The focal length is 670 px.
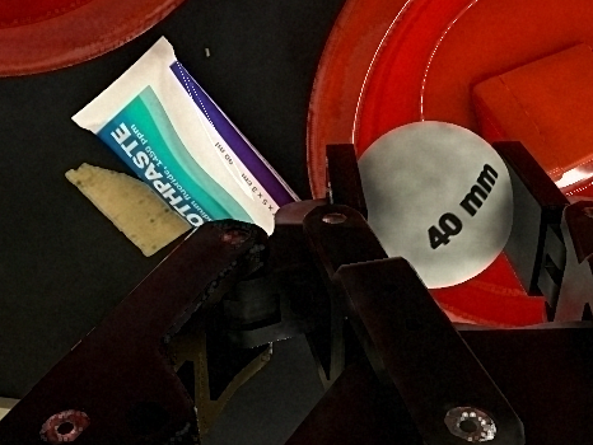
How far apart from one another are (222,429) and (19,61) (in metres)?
0.21

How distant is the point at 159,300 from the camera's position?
4.10 inches

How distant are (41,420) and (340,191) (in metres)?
0.08

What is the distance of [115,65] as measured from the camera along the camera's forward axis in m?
0.24

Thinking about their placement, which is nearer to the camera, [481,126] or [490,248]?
[490,248]

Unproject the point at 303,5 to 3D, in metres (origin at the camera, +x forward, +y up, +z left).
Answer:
(0.235, 0.077, -0.003)

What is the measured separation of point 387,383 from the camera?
8.6 cm

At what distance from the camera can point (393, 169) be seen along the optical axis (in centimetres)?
14.6

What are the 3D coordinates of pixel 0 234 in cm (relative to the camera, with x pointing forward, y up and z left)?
(27.9, -0.5, 12.1)

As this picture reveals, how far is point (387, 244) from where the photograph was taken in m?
0.15

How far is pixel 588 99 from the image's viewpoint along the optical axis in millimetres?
225

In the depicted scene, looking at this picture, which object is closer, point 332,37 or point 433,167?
point 433,167

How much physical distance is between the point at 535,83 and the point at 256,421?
0.20m

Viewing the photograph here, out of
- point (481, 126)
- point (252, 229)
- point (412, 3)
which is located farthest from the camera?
point (481, 126)

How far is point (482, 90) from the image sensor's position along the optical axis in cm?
24.1

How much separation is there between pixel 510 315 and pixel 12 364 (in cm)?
22.0

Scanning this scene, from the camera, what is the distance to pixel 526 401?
88 millimetres
